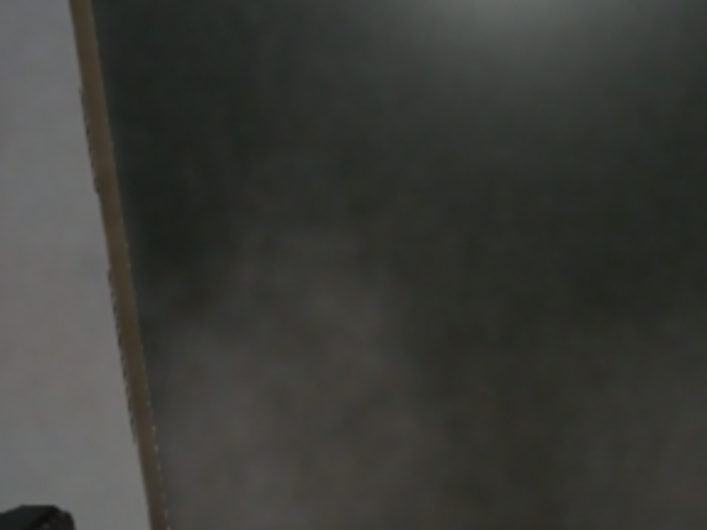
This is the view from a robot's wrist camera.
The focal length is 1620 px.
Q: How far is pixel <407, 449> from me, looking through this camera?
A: 17.0 cm
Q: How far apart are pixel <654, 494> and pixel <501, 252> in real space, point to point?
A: 3.3 cm
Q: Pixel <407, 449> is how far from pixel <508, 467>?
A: 1.1 cm
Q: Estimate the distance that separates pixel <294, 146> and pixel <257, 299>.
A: 1.7 cm
